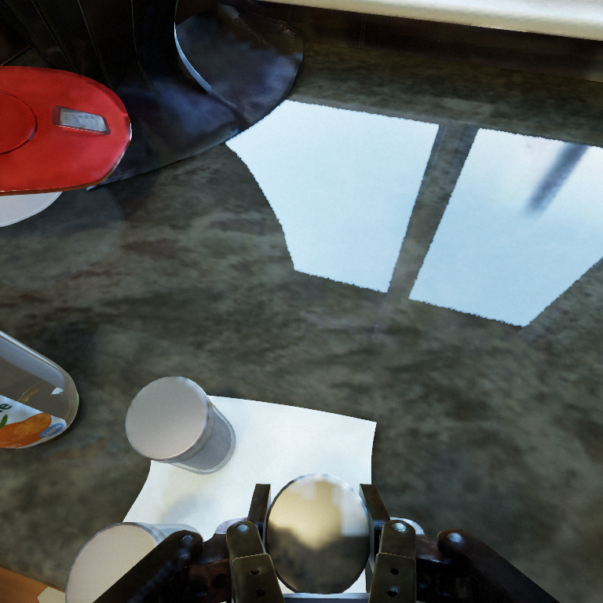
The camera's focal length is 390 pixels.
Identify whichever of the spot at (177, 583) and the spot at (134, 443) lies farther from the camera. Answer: the spot at (134, 443)
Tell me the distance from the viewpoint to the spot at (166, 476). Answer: 10.8 inches
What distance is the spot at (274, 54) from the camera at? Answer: 19.6 inches
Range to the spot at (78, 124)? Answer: 13.5 inches
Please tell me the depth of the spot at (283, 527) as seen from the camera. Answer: 6.2 inches
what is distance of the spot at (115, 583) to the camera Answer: 4.5 inches
